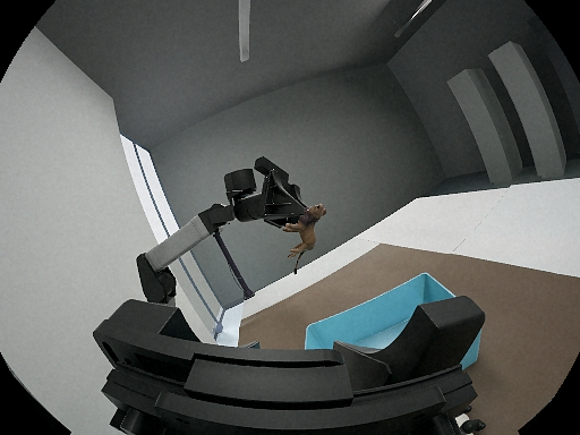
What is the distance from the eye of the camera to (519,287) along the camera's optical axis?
0.28 metres

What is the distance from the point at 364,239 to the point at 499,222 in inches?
31.27

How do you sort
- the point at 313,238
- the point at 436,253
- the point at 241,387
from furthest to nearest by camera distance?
the point at 436,253 → the point at 313,238 → the point at 241,387

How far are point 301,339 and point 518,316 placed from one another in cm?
59.4

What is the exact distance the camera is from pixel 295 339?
629 millimetres

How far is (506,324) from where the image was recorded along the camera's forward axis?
0.24 metres

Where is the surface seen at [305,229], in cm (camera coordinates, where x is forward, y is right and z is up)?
(37.9, 2.6, -2.1)

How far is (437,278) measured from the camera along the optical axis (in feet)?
1.77

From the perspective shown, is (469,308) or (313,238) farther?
(313,238)

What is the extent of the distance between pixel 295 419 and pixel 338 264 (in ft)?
3.68

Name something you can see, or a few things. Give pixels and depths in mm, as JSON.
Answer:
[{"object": "brown lion toy", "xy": [305, 231], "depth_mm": 381}]

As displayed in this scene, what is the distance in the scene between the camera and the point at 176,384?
3.2 cm

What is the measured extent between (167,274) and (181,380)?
22.58 inches

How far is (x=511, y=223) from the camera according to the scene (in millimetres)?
479

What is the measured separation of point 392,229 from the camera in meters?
1.17

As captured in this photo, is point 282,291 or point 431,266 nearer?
point 431,266

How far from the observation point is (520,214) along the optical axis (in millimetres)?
474

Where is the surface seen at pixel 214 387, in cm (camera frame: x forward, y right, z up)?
(2.8, -1.3, -2.9)
